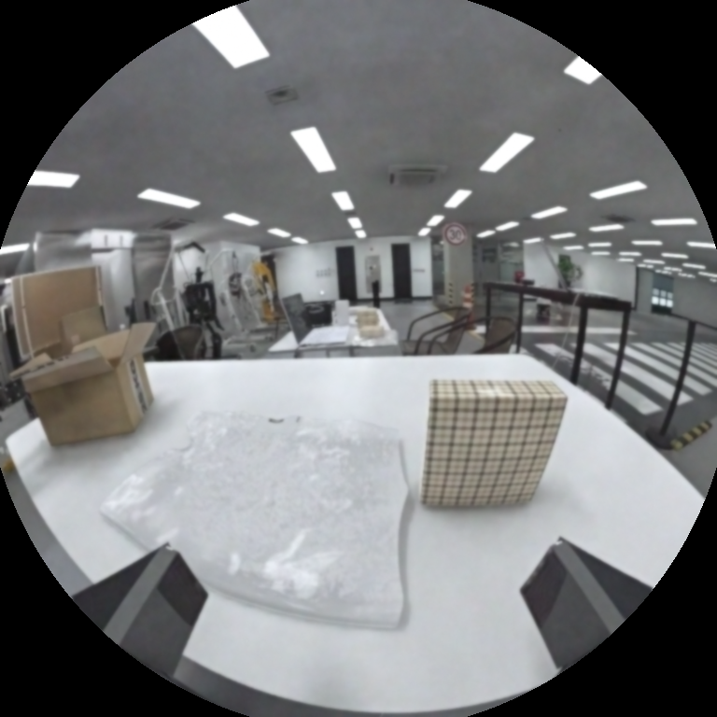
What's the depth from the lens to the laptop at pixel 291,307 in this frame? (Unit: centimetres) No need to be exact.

120 cm

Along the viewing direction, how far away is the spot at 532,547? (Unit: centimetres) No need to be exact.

12 cm

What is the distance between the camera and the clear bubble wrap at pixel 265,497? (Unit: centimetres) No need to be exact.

18 cm

